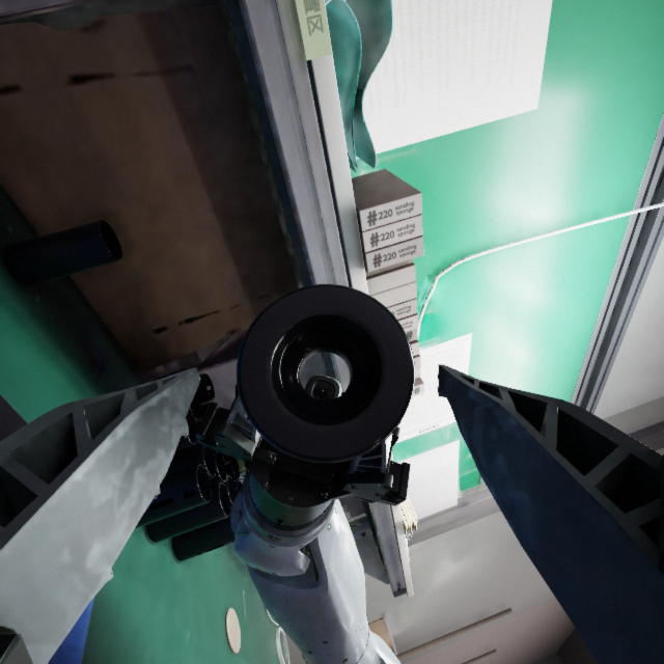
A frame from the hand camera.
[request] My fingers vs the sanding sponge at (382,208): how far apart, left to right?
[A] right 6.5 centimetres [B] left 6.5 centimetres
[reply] A
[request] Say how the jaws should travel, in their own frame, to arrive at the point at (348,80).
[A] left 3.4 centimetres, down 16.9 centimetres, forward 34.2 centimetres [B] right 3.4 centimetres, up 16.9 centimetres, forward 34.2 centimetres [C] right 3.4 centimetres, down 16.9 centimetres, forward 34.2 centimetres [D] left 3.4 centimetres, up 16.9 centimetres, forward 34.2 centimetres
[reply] B
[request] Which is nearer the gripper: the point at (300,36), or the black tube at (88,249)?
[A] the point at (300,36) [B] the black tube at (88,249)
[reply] A
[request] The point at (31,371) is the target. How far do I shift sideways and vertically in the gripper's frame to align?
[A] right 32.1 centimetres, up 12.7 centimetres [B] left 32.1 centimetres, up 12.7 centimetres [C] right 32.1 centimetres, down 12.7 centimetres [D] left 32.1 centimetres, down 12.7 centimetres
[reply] D
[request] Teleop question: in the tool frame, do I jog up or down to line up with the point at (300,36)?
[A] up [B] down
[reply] A
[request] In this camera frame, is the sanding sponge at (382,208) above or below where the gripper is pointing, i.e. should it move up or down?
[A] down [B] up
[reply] B
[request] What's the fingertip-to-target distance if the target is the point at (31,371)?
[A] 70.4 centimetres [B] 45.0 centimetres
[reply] B
